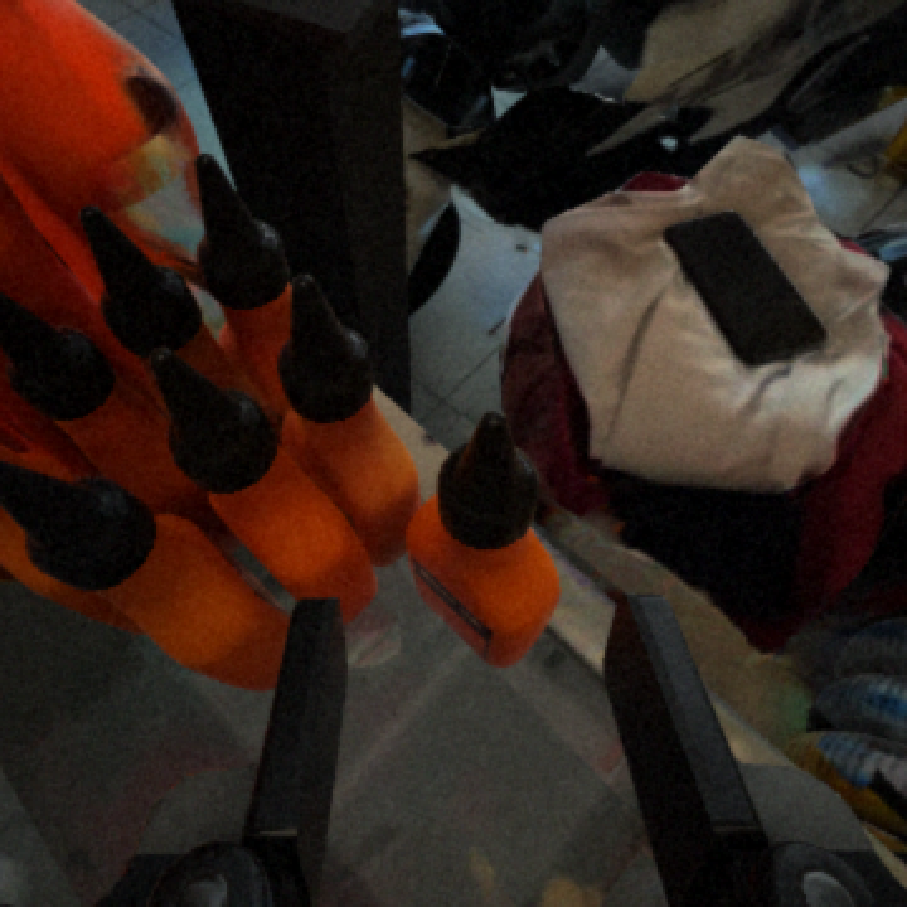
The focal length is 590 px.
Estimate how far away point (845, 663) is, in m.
0.882
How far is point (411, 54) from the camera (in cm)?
118.9
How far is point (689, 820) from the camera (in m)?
0.072
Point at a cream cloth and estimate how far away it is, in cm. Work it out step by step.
Location: (598, 301)
Edge pixels: (554, 351), (884, 292)
Apparent size = √((884 − 554)² + (351 − 292)²) = 335 px
Actual size ≈ 28.5 cm
Distance = focal length × actual size ÷ apparent size = 590 × 28.5 ÷ 335 = 50.2 cm
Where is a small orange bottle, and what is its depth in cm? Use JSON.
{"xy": [109, 560], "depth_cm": 13.8}
